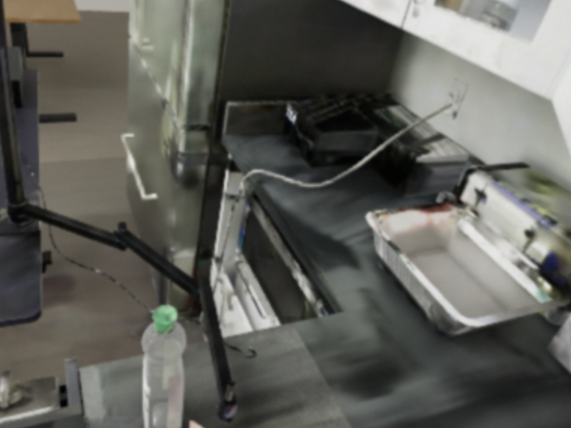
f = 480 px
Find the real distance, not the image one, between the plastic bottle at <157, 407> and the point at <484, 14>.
0.837 meters

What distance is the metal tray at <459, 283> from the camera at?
1.126 meters

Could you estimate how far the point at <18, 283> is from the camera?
0.905 meters

